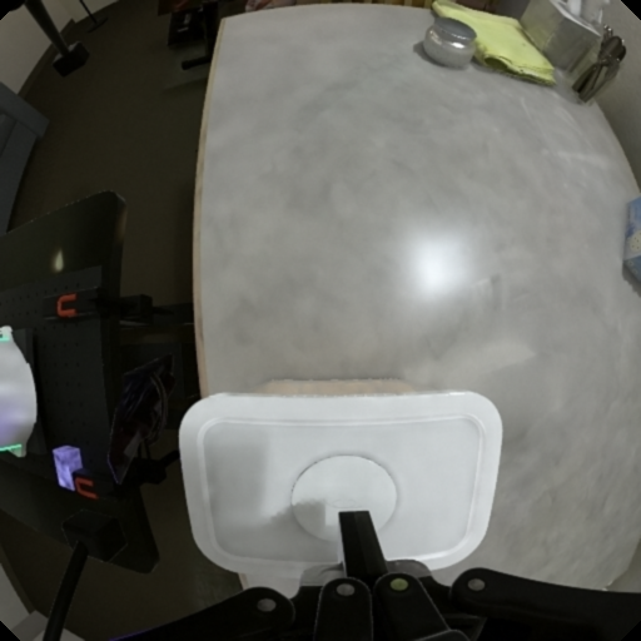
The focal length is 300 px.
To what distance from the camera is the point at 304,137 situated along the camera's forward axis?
31.1 cm

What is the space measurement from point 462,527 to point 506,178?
376 mm

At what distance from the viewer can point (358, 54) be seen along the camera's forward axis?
1.059 feet

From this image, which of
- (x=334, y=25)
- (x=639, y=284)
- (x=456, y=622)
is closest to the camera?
(x=456, y=622)

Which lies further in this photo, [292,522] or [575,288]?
[575,288]

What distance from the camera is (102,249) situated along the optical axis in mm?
319

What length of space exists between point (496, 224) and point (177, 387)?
85.2cm

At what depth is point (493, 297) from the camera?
0.955 ft

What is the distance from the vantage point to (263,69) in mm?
323

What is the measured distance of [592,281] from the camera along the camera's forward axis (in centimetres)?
28.9

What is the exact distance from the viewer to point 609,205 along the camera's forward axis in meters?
0.297

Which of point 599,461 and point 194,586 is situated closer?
point 599,461

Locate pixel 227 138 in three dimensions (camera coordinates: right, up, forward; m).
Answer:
(-0.115, 0.224, 0.313)

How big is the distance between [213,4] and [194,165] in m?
0.933

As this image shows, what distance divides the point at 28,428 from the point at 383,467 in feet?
1.429

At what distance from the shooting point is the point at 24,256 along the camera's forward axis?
12.80 inches

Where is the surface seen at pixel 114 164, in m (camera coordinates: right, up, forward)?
(-1.040, 0.787, 1.136)
